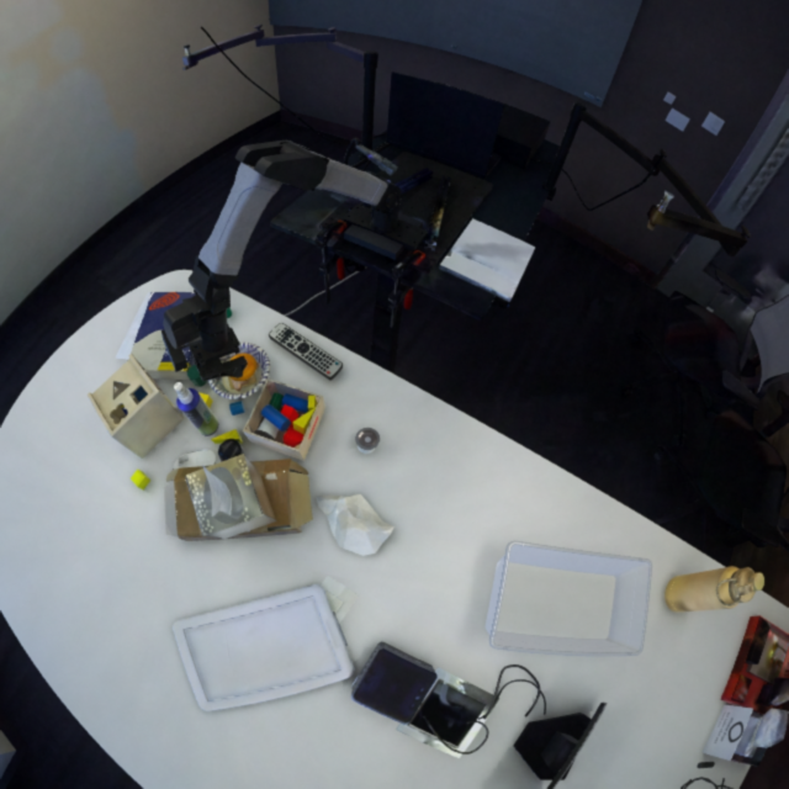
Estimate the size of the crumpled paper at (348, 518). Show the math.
True size ≈ 15.3 cm
Endpoints: (324, 495), (379, 548)
Size in the image = √((379 - 324)² + (548 - 495)²) = 76 px
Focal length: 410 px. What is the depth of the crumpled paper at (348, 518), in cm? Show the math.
Distance from the camera = focal length × true size / size in the image = 410 × 15.3 / 76 = 82.5 cm
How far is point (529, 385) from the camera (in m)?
1.847
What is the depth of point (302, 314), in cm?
193.6
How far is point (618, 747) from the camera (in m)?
0.575
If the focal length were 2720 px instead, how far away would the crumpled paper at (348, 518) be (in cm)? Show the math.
Distance from the camera = focal length × true size / size in the image = 2720 × 15.3 / 76 = 547.6 cm
